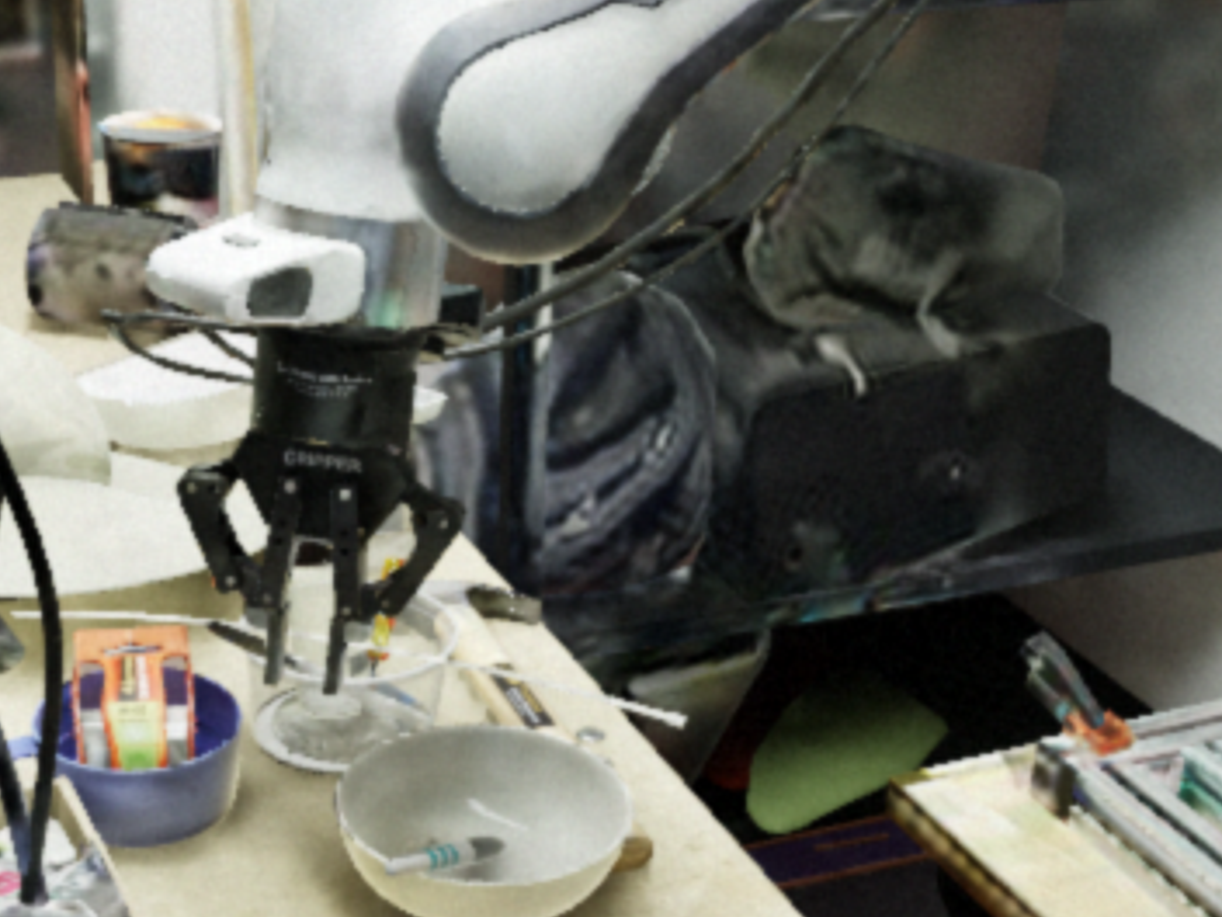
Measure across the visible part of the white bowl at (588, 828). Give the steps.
Real size ~ 13.7 cm
Edge pixels: (340, 826), (630, 826)
Size in pixels = 630 - 340 = 290 px
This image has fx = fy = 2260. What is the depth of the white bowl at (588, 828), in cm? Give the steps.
Distance from the camera = focal length * real size / size in pixels = 2260 * 13.7 / 290 = 106.8 cm
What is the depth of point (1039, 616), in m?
2.757
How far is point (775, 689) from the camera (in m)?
2.477
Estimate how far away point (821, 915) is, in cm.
219.6
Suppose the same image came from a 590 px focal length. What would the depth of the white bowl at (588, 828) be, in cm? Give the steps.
Distance from the camera = focal length * real size / size in pixels = 590 * 13.7 / 290 = 27.9 cm
